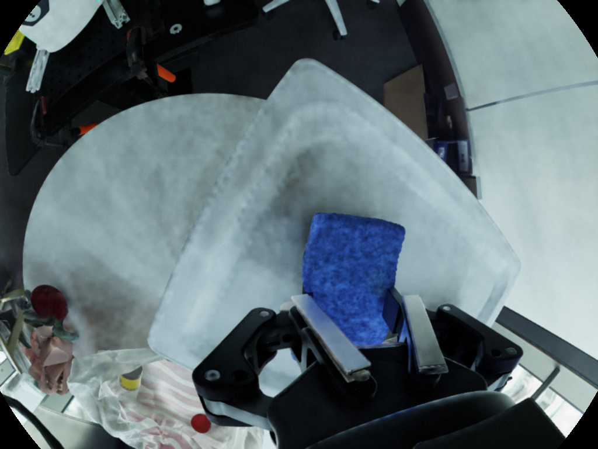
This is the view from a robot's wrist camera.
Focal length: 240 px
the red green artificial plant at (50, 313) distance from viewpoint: 228 millimetres.
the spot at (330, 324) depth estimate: 90 millimetres.
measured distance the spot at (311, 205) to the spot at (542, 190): 1043 millimetres.
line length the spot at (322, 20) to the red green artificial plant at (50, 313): 1509 millimetres.
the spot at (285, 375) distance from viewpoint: 182 millimetres.
